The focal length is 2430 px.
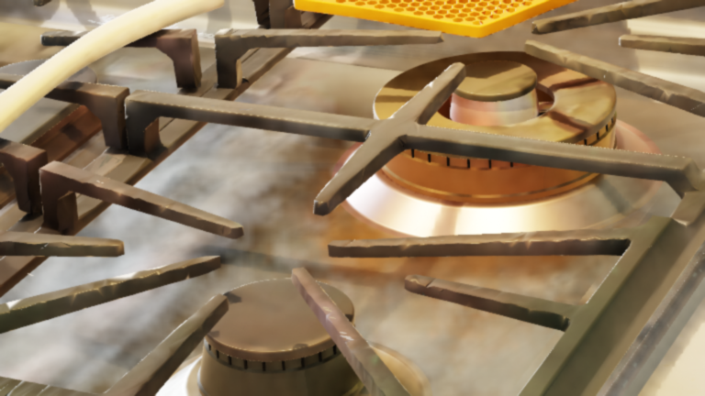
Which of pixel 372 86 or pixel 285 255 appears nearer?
pixel 285 255

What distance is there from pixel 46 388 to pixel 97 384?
0.151 meters

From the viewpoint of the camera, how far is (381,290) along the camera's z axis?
1086mm

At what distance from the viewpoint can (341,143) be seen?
1228 millimetres

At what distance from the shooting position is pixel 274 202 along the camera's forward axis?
117.3 centimetres

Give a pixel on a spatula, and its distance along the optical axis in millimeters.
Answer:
(18, 99), 1077 millimeters

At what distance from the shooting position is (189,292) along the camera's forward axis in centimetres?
109.6

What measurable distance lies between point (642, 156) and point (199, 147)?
0.296 meters

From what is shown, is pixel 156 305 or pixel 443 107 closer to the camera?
pixel 156 305

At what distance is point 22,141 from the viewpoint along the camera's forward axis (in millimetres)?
1179

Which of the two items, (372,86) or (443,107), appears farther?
(372,86)

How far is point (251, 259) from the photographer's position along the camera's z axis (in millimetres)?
1121

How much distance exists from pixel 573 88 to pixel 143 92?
0.693 ft

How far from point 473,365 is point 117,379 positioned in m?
0.151

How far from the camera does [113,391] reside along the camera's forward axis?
871 mm

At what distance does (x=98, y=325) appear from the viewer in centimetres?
107.4

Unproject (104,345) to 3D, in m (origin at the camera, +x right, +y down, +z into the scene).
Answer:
(-0.108, 0.064, 1.058)

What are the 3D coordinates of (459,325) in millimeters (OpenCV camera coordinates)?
(46, 55, 1052)
